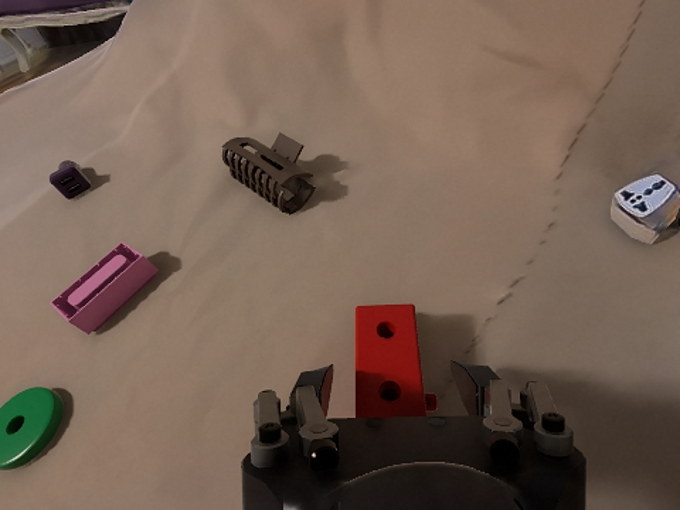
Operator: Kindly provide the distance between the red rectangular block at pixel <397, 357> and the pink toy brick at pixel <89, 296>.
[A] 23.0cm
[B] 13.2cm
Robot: A
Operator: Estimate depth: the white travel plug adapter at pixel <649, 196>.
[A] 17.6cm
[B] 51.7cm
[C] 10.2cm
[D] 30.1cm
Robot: D
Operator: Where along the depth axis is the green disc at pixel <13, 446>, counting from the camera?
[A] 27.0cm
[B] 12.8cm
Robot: A
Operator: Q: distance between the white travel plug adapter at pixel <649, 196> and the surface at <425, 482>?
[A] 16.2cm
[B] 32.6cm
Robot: B
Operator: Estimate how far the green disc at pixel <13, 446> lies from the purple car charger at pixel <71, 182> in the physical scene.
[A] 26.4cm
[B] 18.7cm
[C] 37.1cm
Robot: A
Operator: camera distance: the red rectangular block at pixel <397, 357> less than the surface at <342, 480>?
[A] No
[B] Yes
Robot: A
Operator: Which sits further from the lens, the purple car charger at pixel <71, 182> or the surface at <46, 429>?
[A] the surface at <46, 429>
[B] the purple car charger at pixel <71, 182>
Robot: B
